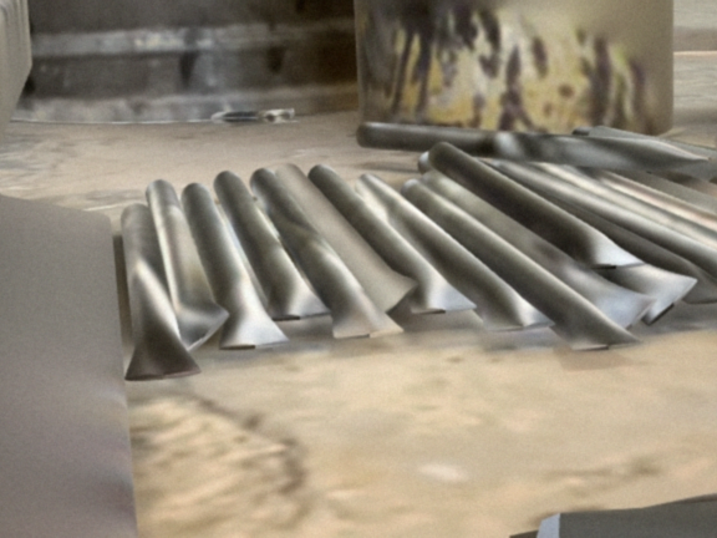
In this picture, how far from the camera is the spot at (392, 143) (cm)? Just the number.
Answer:
61.5
Which is the more faraway one, the spot at (39, 243) or the spot at (79, 434)?
Answer:
spot at (39, 243)
What's the camera's distance to the spot at (657, 85) (cm)? Just the number.
Answer:
67.6
i need the depth for the spot at (240, 199)
Report lengths in cm. Just the number.
Answer:
51.2
What's the camera depth reading for the spot at (433, 285) (cm)? Just the number.
Answer:
38.9
How far off is the spot at (438, 237) from whoever took this picture (cm)? Just the number.
Answer:
43.7
